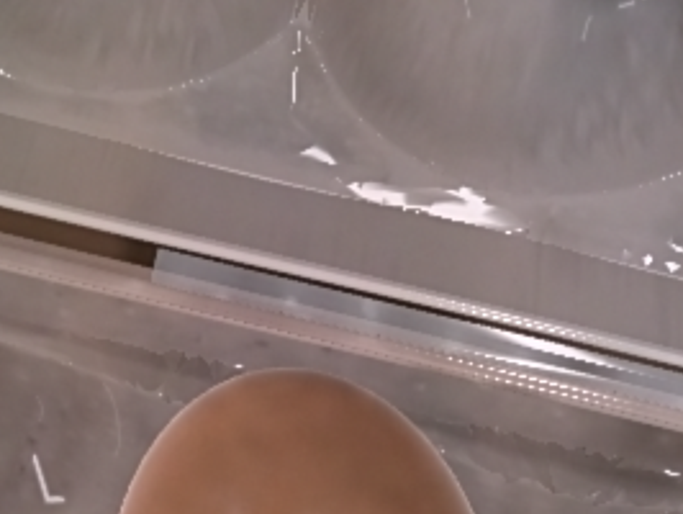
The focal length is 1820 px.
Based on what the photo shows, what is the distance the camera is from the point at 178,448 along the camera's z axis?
0.615ft

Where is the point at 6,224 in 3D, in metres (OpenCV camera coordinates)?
(-0.040, -0.004, 0.215)

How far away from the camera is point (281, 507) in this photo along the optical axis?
0.180 m

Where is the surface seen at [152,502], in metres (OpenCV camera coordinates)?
(-0.019, 0.025, 0.187)

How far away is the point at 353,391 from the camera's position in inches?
7.55

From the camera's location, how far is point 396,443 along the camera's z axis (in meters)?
0.188

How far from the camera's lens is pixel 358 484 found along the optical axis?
182 mm

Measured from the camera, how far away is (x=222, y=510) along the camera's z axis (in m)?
0.181

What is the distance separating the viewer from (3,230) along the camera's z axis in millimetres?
215

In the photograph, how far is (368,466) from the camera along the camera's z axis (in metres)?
0.184

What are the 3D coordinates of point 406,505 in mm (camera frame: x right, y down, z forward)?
(7, 25, 184)

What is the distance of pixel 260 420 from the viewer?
0.185 meters
